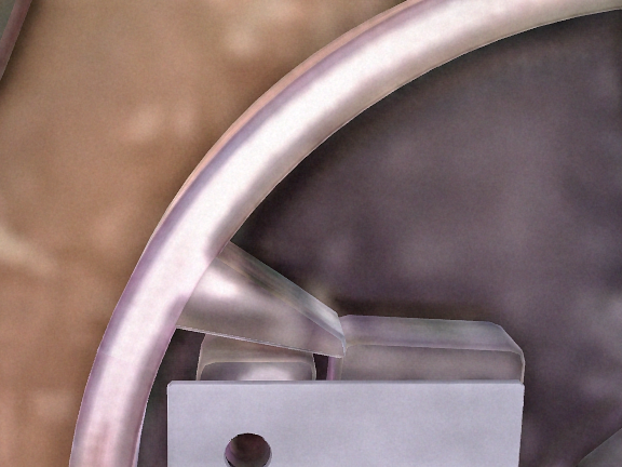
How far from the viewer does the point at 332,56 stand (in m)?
0.105

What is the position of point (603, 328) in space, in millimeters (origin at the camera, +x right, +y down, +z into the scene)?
(39, 13, 125)

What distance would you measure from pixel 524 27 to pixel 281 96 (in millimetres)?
28

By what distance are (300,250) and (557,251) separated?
0.110 feet

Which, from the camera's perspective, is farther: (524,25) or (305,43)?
(305,43)

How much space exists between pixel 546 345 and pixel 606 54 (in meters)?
0.038

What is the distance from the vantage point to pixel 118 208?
129 millimetres

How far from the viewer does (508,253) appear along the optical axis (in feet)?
0.400

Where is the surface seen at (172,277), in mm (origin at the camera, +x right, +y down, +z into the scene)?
(-16, 5, 108)

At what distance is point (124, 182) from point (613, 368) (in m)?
0.071

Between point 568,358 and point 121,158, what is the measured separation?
2.61 inches

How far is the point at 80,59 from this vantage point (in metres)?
0.125

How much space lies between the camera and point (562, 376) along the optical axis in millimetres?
126

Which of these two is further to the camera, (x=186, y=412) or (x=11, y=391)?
(x=11, y=391)

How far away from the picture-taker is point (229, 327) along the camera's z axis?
11.0 centimetres

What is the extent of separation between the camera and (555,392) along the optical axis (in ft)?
0.414

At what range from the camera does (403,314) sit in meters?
0.123

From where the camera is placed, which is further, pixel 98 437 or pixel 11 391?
pixel 11 391

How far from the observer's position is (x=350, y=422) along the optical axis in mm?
111

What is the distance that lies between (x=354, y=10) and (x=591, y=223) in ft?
0.138

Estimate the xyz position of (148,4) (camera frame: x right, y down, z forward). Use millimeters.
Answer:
(-22, -30, 124)
